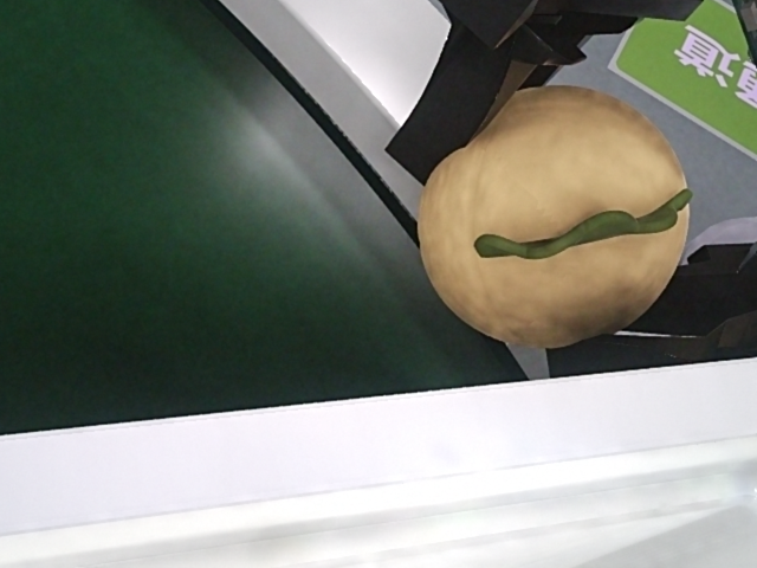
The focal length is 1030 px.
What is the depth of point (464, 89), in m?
0.303
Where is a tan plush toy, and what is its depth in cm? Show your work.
Position in the image: (516, 215)
Endpoints: (457, 316), (657, 129)
Span in the image = √((657 − 457)² + (316 − 129)²) = 274 px
Actual span ≈ 8.3 cm
Depth = focal length × actual span / span in the image = 1030 × 8.3 / 274 = 31.2 cm
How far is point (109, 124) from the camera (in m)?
0.426
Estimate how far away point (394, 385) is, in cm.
40.5
